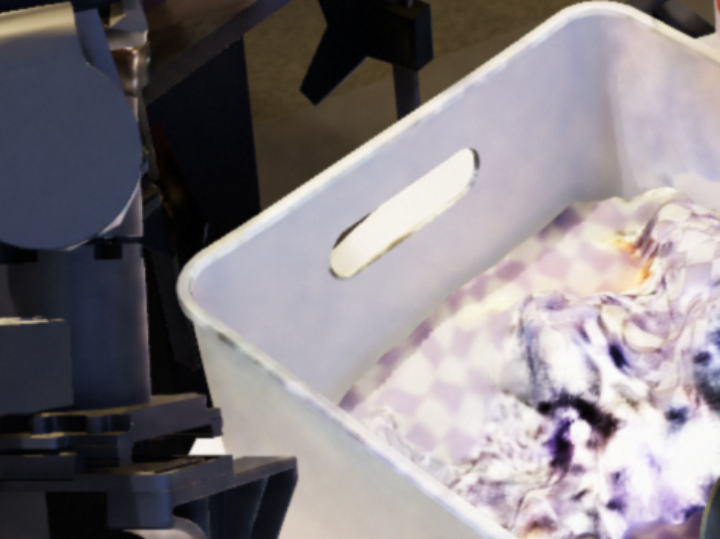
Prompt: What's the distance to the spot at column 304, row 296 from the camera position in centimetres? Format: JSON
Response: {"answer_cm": 86.8}

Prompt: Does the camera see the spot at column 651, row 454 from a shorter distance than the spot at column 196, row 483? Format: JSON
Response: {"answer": false}

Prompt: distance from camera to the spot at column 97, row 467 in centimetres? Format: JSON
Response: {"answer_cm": 57.8}

